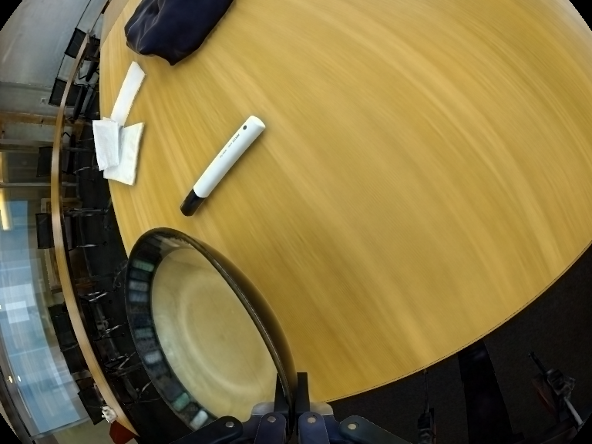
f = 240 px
1. Estimate depth: the white marker at pixel (215, 176).
0.242 m.
2. Along the viewing direction, how far away is the paper towel at pixel (123, 104)?
0.408 m.
3. Camera-to-pixel (149, 109) range?
0.349 m.
4. what's the real distance the white marker at pixel (215, 176) to the paper towel at pixel (123, 104)
0.411 m.
5. So how far away from us is pixel (459, 405) in this picture?
0.693 m.
6. depth from camera for pixel (556, 256)
0.107 m.
7. For this image, determine the depth of pixel (465, 378).
0.364 m.
8. Please tell me the depth of pixel (456, 5) as seen from the camera.
0.123 m.
